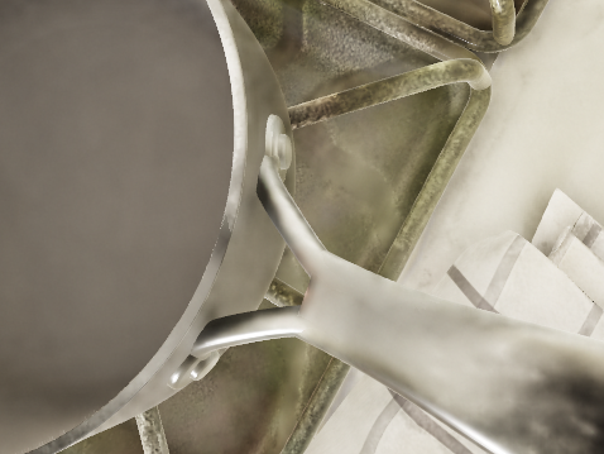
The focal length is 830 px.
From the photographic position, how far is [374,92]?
276 millimetres

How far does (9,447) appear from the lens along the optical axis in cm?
23.0

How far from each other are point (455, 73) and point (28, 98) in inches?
6.06

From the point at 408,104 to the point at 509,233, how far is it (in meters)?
0.079

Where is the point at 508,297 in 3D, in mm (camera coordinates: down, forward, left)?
(22, 256, -64)

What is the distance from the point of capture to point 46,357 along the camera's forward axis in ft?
0.956

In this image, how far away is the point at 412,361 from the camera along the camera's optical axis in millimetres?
172

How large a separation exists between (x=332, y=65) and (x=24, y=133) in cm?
12.3

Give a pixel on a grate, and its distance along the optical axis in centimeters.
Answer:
[453,65], 27.3 centimeters

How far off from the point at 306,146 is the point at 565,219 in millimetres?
107

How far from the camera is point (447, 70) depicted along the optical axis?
0.893ft

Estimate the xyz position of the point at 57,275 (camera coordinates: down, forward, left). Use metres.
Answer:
(0.016, 0.293, 0.085)

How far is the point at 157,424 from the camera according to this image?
0.942 feet

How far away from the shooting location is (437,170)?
0.301 metres

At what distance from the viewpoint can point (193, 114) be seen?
0.287 meters
